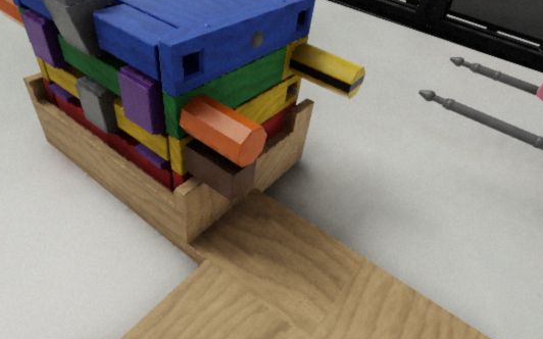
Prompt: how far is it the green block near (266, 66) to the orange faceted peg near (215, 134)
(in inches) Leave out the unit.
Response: 1.7

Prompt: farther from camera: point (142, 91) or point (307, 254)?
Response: point (307, 254)

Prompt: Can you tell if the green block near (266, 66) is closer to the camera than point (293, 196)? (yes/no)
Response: Yes.

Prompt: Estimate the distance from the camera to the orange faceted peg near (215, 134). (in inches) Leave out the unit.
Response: 3.7

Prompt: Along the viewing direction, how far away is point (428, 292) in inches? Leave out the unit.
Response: 5.3

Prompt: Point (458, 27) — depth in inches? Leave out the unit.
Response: 16.6

